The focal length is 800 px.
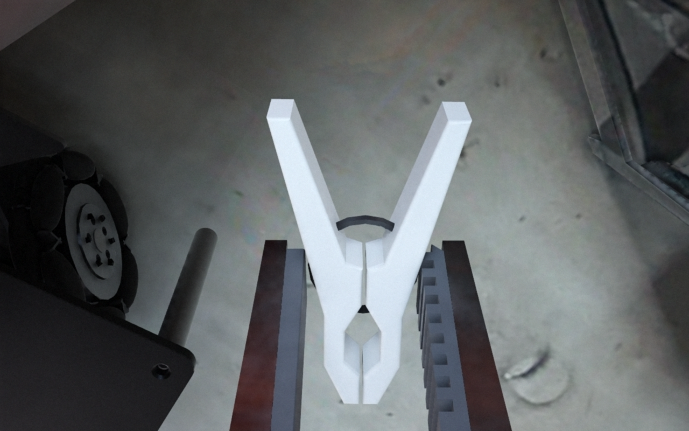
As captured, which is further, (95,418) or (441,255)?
(95,418)

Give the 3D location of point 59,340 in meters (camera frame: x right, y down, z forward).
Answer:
(-0.181, 0.079, 0.511)

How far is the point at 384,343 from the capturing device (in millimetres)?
134

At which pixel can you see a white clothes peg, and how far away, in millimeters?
(341,263), 127 millimeters

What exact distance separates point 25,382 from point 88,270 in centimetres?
19.8

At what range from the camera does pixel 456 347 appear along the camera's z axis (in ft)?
0.371

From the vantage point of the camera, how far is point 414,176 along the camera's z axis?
0.127m

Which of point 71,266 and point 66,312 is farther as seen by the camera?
point 71,266

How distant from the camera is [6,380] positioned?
1.725 feet

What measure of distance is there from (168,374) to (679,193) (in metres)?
0.483

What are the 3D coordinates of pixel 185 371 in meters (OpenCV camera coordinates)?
(-0.103, 0.101, 0.522)

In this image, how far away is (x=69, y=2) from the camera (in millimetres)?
398

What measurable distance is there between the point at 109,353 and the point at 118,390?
0.030 m

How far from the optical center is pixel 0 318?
0.504 m

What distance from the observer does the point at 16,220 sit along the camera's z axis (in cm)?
66.4

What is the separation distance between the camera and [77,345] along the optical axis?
513mm

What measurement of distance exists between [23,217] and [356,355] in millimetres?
589

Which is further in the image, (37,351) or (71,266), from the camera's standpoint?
(71,266)
